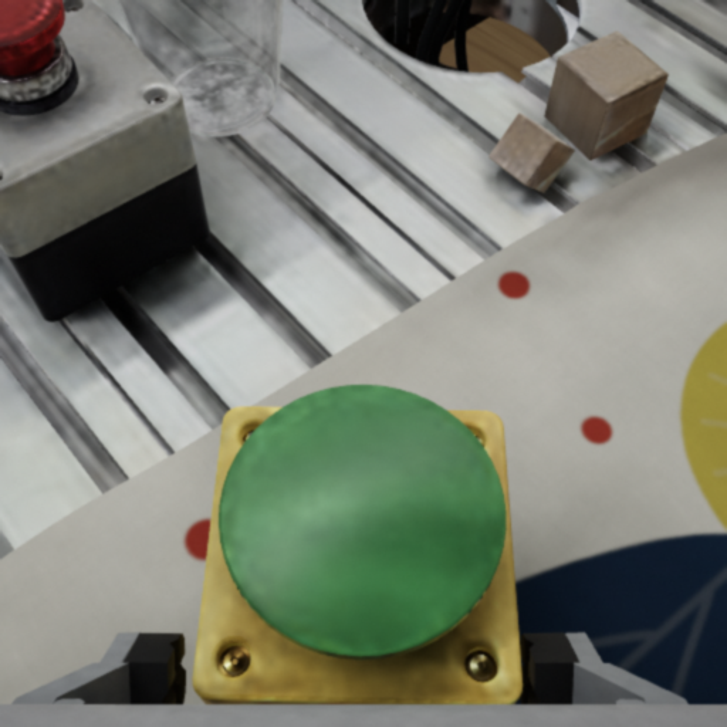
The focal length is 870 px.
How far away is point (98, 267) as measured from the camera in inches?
11.99

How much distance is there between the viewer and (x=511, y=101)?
1.223ft

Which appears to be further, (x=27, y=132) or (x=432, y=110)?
(x=432, y=110)

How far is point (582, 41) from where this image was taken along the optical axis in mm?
404

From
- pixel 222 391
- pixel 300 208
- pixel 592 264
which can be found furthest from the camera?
pixel 300 208

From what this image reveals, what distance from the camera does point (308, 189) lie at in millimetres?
346

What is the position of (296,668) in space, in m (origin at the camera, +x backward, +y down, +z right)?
(-0.186, 0.065, -0.014)

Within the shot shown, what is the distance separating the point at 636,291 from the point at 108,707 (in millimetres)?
234

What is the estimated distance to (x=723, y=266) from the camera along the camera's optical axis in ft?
1.038

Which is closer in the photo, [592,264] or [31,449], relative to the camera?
[31,449]

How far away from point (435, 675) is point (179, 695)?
0.193 ft

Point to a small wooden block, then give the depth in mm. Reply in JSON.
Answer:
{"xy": [523, 155], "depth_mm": 333}

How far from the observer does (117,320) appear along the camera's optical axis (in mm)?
313

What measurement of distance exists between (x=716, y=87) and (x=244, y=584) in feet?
1.037

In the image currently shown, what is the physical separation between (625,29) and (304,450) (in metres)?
0.303

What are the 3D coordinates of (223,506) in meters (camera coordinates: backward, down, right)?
(-0.183, 0.030, -0.030)

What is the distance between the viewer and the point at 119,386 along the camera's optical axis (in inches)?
11.78

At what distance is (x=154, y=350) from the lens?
317mm

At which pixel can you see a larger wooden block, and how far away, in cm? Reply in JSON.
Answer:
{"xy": [612, 100], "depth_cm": 32.8}
